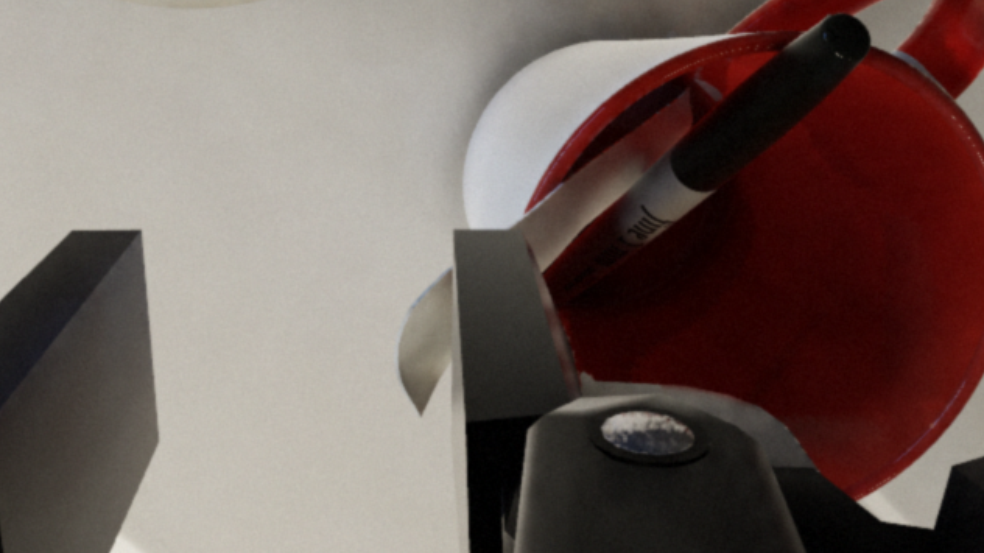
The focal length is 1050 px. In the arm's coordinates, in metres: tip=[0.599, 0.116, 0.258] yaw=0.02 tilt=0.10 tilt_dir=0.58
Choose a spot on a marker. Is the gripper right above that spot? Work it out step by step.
Marker: pixel (581, 262)
Where the gripper would land: (318, 101)
Offset right in the picture ≈ 0.061 m
Offset up in the picture ≈ -0.034 m
Picture right, in the arm's axes = (cos(yaw), sin(yaw)) = (cos(0.02), sin(0.02)) = (1.000, 0.020)
Picture up, in the arm's axes = (-sin(yaw), cos(yaw)) = (-0.020, 1.000)
Move = offset right · picture right + offset up · picture up = 0.061 · (1.000, 0.020) + (-0.034) · (-0.020, 1.000) = (0.062, -0.033) m
Target = tip + move = (0.599, 0.116) + (0.062, -0.033) = (0.661, 0.083) m
Distance to move = √(0.062² + (-0.033)²) = 0.070 m
Lined up (within 0.02 m)? 0.070 ≥ 0.02, so no
